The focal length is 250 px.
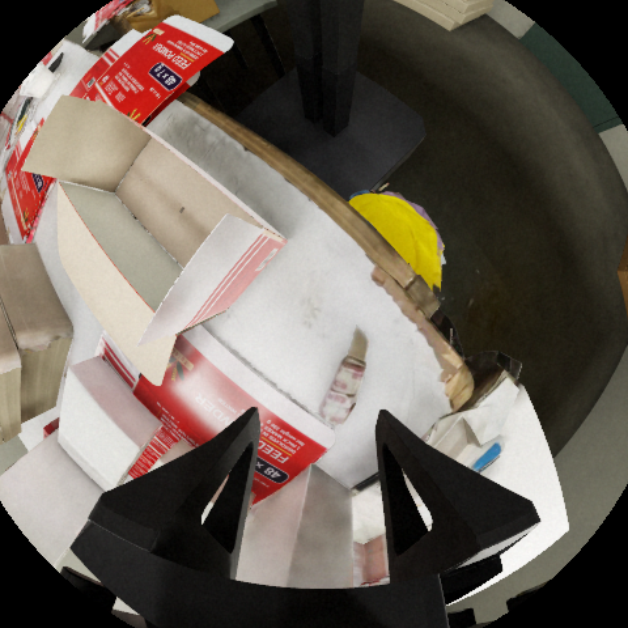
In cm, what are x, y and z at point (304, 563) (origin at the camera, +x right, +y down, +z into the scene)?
(-0.7, 21.2, 13.9)

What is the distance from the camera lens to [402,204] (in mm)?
349

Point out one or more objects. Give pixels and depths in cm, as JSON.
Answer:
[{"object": "white block", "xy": [98, 419], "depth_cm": 19.5}, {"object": "white sheets", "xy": [482, 419], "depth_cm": 25.2}, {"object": "open cardboard box", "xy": [216, 245], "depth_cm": 10.0}, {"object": "flattened red box", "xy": [149, 72], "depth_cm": 17.3}]

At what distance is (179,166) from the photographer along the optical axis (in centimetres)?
21.2

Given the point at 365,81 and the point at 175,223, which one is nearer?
the point at 175,223

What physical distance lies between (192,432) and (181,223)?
0.778 feet

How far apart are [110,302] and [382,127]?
0.982 meters

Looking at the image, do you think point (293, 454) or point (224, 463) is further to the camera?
point (293, 454)

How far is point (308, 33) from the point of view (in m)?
0.303

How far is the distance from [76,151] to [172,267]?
172 mm

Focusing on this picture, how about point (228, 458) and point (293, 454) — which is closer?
point (228, 458)

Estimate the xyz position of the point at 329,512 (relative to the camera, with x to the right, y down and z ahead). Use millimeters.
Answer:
(18, 219, 217)

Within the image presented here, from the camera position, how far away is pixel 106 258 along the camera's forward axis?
144 mm

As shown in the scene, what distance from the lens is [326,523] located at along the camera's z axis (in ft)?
0.653

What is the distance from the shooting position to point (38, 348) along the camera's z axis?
198 millimetres

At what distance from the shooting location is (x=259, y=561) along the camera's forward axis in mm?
154

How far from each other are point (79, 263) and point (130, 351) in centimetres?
10.8

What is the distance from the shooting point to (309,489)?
8.93 inches
